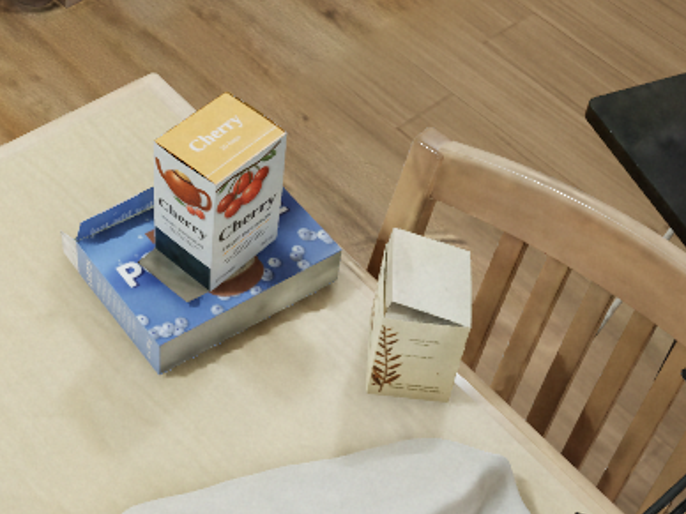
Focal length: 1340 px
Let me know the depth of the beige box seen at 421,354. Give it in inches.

43.3 inches

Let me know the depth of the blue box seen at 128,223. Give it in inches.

46.6 inches

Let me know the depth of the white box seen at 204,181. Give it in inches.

41.3 inches

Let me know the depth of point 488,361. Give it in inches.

83.5 inches

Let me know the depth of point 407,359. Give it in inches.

43.6 inches

